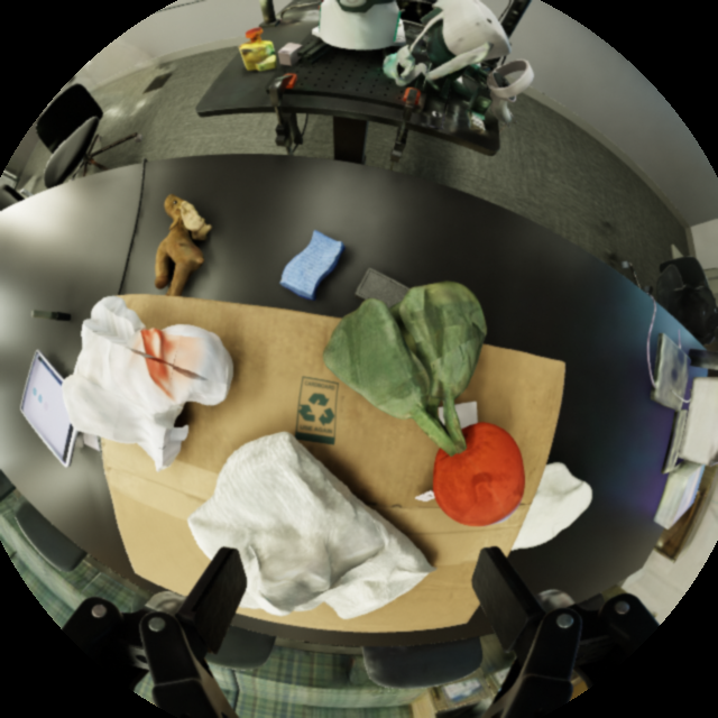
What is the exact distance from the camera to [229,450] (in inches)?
8.02

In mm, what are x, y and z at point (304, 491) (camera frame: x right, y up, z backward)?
(-38, -92, -174)

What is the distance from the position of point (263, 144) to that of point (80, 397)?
1.597 m

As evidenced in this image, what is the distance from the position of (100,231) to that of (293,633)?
3.879 feet

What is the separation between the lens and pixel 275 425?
0.205 m

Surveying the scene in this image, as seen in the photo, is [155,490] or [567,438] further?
[567,438]

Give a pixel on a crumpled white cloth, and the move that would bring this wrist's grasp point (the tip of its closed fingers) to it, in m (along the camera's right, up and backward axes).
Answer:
[164, 371], offset (-0.131, 0.068, -0.063)

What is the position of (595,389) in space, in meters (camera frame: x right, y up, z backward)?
(0.583, -0.076, -0.507)

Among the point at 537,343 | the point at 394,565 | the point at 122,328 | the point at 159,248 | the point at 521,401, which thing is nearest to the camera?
the point at 122,328

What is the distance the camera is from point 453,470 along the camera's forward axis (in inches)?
6.38

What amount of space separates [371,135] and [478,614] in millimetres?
2096

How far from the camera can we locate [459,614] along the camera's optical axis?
22.6 cm

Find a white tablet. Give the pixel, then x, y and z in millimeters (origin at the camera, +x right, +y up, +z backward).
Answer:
(47, 376), at (-789, -44, -378)

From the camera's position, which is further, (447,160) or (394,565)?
(447,160)

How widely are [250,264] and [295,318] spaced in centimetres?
32.4

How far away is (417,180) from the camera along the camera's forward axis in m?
0.464

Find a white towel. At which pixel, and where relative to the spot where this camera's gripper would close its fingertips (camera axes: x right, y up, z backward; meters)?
(348, 563), offset (-0.009, -0.084, -0.085)

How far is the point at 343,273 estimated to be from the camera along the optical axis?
1.521 ft

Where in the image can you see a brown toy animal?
(167, 251)

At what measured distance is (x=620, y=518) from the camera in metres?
0.545

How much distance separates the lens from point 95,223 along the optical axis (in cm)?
41.9

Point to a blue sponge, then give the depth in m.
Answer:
[306, 272], 0.438 m
